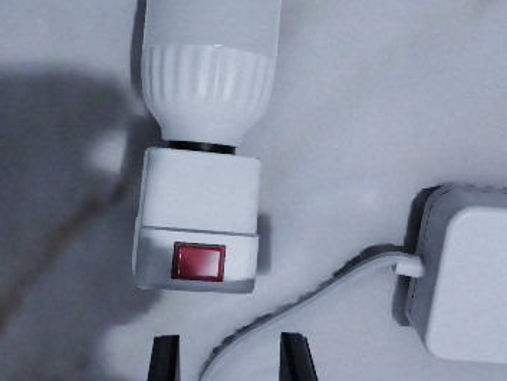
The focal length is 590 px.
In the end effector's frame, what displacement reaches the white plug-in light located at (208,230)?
left: 0.6 cm / up: 2.5 cm / forward: 3.7 cm
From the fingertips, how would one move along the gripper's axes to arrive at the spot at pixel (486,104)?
right: 11.4 cm / up: 5.4 cm / forward: 10.6 cm
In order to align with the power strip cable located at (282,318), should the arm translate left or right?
right
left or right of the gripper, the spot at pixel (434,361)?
right
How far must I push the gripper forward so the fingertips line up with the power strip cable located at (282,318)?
10.0 cm
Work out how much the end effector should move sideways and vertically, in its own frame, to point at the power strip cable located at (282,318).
right: 2.8 cm / down: 4.7 cm
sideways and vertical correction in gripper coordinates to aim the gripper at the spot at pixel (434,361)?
right: 10.5 cm / down: 7.5 cm
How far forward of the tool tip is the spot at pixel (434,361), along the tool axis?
10.5 cm
